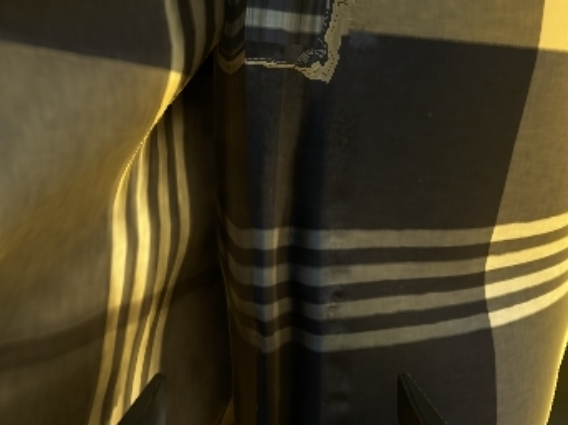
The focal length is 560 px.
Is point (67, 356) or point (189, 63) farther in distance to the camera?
point (189, 63)

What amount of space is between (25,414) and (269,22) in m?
0.115

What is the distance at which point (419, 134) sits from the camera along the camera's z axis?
16.8cm

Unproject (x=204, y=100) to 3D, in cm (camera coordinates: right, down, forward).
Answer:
(-2.9, -4.1, 19.9)

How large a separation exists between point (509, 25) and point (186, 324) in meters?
0.148

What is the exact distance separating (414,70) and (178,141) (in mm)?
80

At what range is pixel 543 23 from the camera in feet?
0.558

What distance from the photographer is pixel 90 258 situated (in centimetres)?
14.6

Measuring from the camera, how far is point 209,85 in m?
0.201

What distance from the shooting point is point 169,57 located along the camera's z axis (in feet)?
0.495

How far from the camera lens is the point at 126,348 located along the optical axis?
0.547 ft

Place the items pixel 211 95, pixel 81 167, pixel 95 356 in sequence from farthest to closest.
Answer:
pixel 211 95 → pixel 95 356 → pixel 81 167

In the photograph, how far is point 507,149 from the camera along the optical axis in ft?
0.598

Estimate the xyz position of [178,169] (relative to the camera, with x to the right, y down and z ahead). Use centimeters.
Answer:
(-3.5, -1.5, 18.5)

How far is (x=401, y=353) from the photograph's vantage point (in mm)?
184

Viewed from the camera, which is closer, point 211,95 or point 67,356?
point 67,356

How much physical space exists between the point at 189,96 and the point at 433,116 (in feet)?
0.270

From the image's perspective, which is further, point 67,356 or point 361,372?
point 361,372

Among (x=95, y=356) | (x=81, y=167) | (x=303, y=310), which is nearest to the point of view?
(x=81, y=167)

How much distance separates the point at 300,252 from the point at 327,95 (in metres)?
0.049

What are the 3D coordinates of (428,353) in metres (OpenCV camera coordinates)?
(0.047, 0.046, 0.189)

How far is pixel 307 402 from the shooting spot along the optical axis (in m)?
0.185

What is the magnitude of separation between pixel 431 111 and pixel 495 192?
0.041 metres
